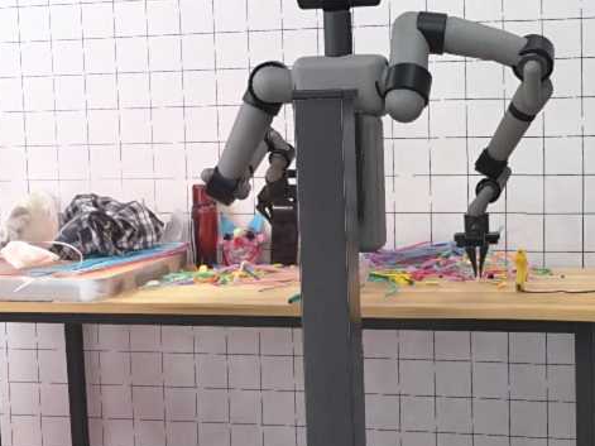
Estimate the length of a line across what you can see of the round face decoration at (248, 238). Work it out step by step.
Physical size ≈ 12.7 cm
Edge pixels: (219, 242), (265, 237)
Size in the image = √((265 - 219)² + (242 - 237)²) = 46 px
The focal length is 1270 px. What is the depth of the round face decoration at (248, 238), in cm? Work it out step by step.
Distance from the camera = focal length × physical size / size in the image = 1270 × 12.7 / 46 = 350.6 cm
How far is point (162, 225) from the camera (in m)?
3.543
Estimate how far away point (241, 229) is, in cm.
348.4
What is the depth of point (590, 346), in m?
2.791
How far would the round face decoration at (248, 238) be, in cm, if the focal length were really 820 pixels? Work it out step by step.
Distance from the camera = focal length × physical size / size in the image = 820 × 12.7 / 46 = 226.4 cm
